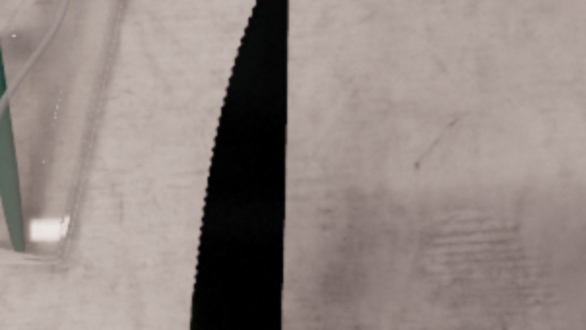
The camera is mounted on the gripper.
<question>Checking: how far is pixel x=381, y=321 from my camera right now, in meters?</question>
<answer>Its depth is about 0.182 m.</answer>
<question>Range to pixel x=484, y=202, in meters?</question>
<answer>0.190 m, roughly.</answer>
<question>please estimate depth for pixel x=332, y=127
Use meters.</question>
<answer>0.194 m.</answer>
<question>Checking: how far is pixel x=169, y=208 from my camera right now, in meters?</question>
<answer>Estimated at 0.187 m.</answer>
<question>What's the camera depth reading for pixel x=375, y=222, in meters?</question>
<answer>Depth: 0.188 m.</answer>
<question>How far off is pixel x=323, y=311 from whoever took this picture, in meters?</question>
<answer>0.182 m.</answer>
